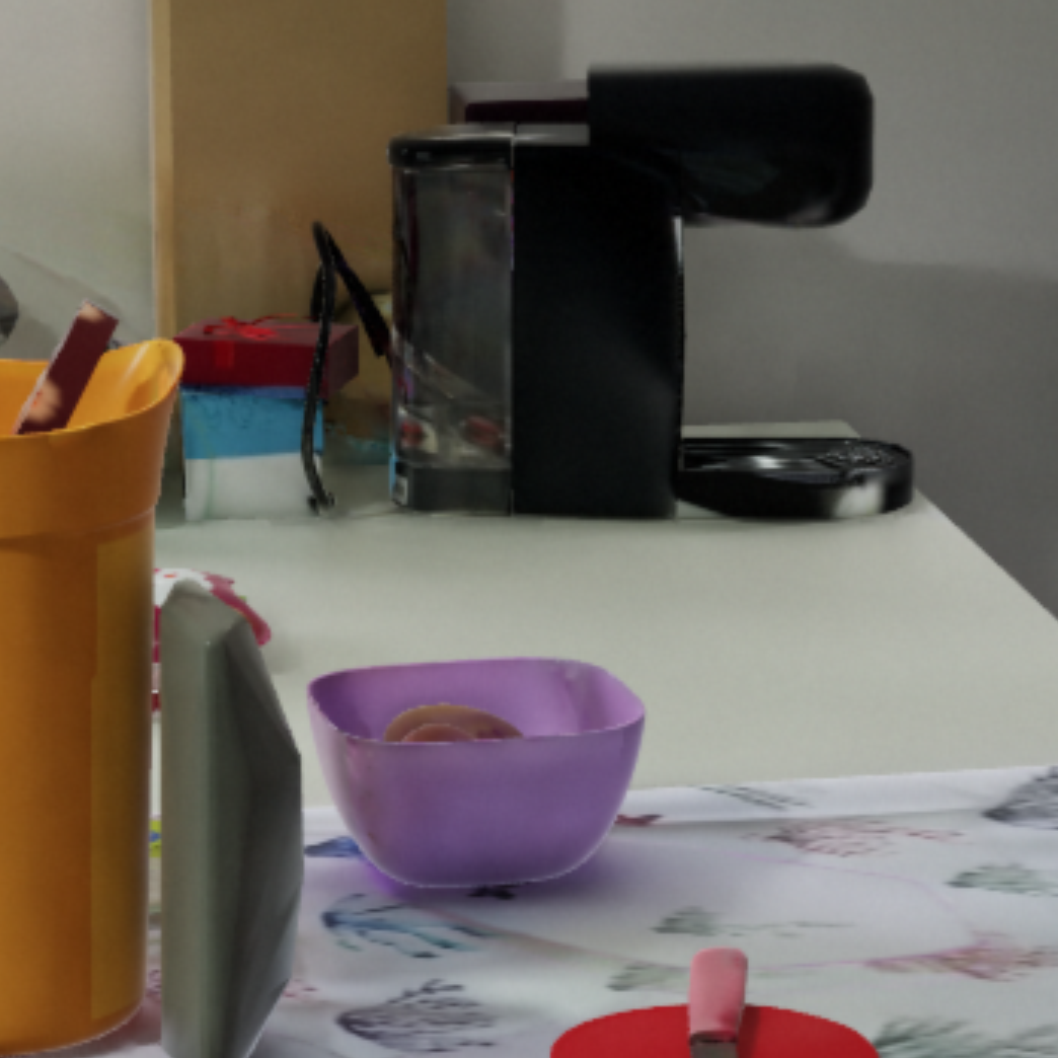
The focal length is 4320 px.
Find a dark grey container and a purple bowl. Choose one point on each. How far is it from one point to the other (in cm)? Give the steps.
Dark grey container: at (220, 694), depth ≈ 145.1 cm
Purple bowl: at (585, 749), depth ≈ 165.7 cm
Offset across the image ≈ 14.8 cm
Depth offset = 165.7 − 145.1 = 20.6 cm
Distance = √(offset across the image² + depth offset²) = √(14.8² + 20.6²) = 25.4 cm
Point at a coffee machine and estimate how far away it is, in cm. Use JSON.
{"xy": [567, 463], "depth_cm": 233.0}
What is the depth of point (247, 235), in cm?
245.5
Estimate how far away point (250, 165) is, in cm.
244.6
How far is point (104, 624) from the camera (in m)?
1.48
